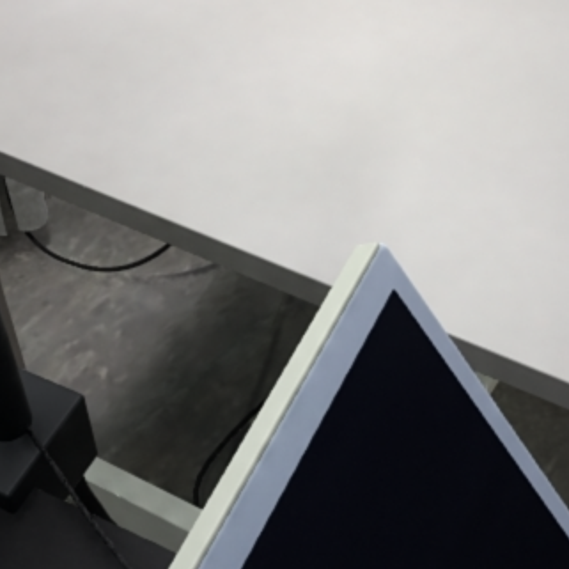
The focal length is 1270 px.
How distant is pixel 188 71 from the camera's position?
3.124 ft

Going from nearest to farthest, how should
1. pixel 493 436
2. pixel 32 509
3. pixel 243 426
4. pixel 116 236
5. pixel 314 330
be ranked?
pixel 314 330
pixel 493 436
pixel 32 509
pixel 243 426
pixel 116 236

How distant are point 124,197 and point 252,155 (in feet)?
0.31

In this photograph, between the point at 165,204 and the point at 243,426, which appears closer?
the point at 165,204

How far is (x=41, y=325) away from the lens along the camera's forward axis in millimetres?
1750

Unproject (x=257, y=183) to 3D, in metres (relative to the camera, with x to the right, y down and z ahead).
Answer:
(-0.018, -0.069, 0.873)

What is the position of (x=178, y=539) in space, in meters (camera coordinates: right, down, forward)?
(-0.112, 0.270, 1.329)

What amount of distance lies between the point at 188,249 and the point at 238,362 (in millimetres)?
846

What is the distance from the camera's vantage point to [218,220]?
0.85 m

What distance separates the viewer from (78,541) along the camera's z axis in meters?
0.57

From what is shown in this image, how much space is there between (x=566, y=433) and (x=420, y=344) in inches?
56.47

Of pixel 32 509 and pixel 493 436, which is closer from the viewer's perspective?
pixel 493 436

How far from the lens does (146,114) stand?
922mm

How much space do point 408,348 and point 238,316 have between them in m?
1.53

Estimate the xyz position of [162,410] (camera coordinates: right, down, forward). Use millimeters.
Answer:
(-160, 164, 1650)

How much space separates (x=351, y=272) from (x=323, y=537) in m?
0.05

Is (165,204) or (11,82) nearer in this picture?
(165,204)

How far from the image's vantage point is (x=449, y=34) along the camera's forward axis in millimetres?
973

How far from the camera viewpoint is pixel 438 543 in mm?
228

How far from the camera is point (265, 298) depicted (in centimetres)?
177.3

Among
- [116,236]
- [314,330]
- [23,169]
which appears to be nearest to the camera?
[314,330]

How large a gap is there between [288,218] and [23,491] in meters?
0.33

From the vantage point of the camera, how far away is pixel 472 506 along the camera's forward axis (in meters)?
0.24
